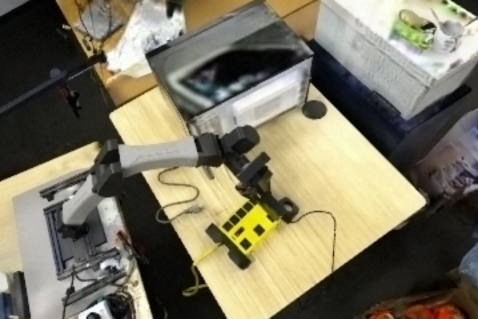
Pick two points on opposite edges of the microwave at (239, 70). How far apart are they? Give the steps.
Real size ≈ 44.5 cm
Endpoints: (166, 103), (303, 42)
Size in pixels = √((303 − 166)² + (103 − 42)²) = 150 px
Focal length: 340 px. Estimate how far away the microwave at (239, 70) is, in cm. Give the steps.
Distance from the camera = focal length × real size / size in pixels = 340 × 44.5 / 150 = 100.9 cm
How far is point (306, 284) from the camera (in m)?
0.964
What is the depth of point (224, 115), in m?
1.021
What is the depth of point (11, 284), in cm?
107.3
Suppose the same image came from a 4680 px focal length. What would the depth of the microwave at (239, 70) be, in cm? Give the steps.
Distance from the camera = focal length × real size / size in pixels = 4680 × 44.5 / 150 = 1388.4 cm
